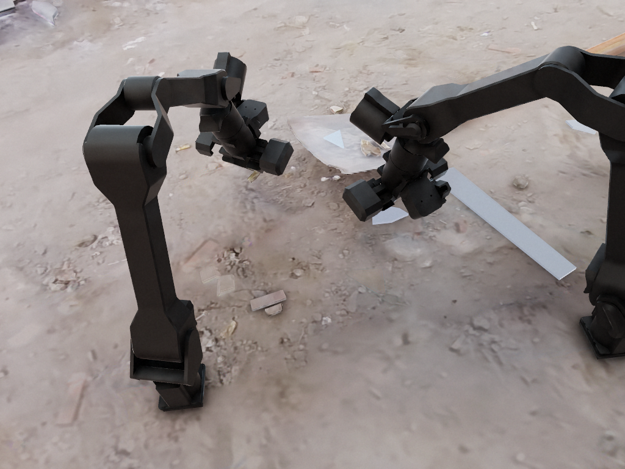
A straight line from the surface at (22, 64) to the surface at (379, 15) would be 1090mm long.
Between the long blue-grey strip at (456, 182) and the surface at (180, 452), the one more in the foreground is the surface at (180, 452).
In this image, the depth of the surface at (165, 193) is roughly 1059mm.
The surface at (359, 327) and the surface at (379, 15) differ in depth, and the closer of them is the surface at (359, 327).
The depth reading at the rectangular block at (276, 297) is 841mm.
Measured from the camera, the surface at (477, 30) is 1375mm away.
